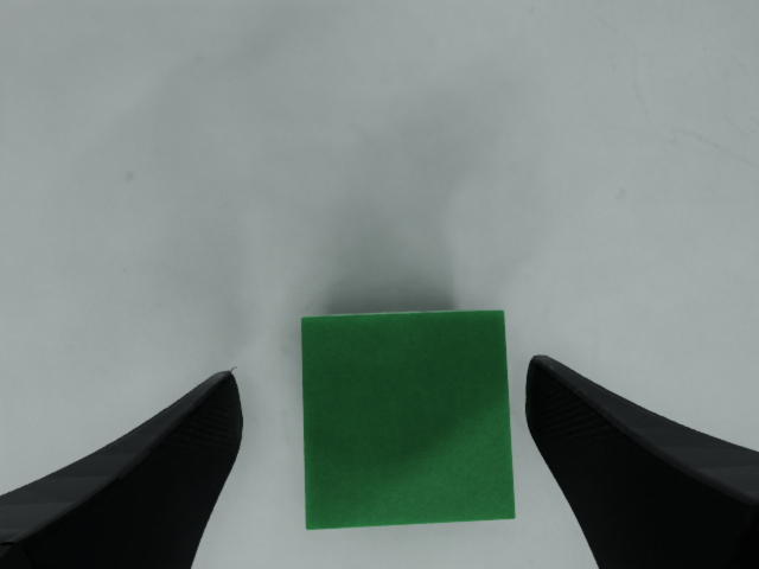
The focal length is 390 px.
Q: Based on the wrist camera image, which vertical direction must the end effector shift to point directly at point (612, 187)? Format: JSON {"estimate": "up"}
In the wrist camera image, what side-to-side and up-down translation aligns the tool tip with point (412, 25)? Answer in cm. A rough figure will do. Format: JSON Positive means right and up. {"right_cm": 1, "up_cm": 11}
Tell me how much farther the gripper must advance to line up with point (612, 187). Answer in cm. A rough figure will do. Format: JSON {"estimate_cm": 5}
Compute the left/right, up/down and forward/back components of the move to point (14, 69), in the hand frame. Answer in cm. A rough figure will do. Format: JSON Use signs: + is right and up and forward. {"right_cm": -14, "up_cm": 10, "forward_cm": 7}
What lateral offset separates point (612, 187) from the gripper's fingertips? Answer in cm. A rough figure will do. Format: JSON Use signs: + is right. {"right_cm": 9}
What is the depth gap between the gripper fingertips and point (412, 25), along the approach direction only? Answer in cm. A rough figure will do. Format: JSON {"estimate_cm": 8}
